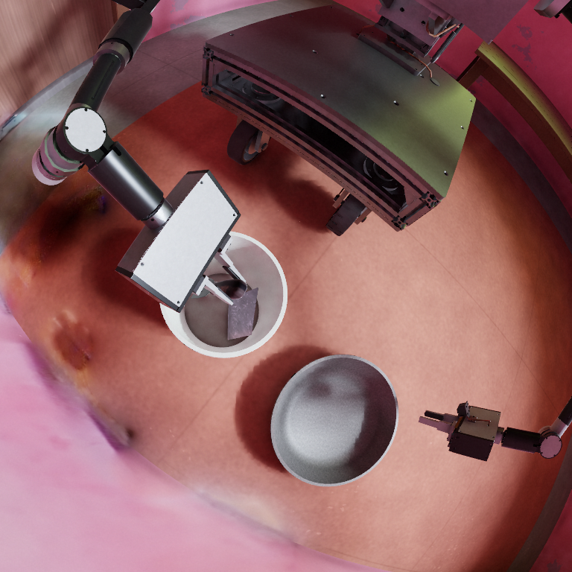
depth from camera for the flat angled sheet at pixel [237, 317]
1: 355 millimeters
2: 581 millimeters

2: 581 millimeters

Say how far the grey pan at pixel [325, 423] is from the flat angled sheet at pixel [237, 317].
1: 327 millimeters
2: 483 millimeters

1: 327 millimeters

Which is farther away in this picture, the spot at pixel [188, 241] or the grey pan at pixel [325, 423]?
1: the spot at pixel [188, 241]
2: the grey pan at pixel [325, 423]

2: the grey pan at pixel [325, 423]

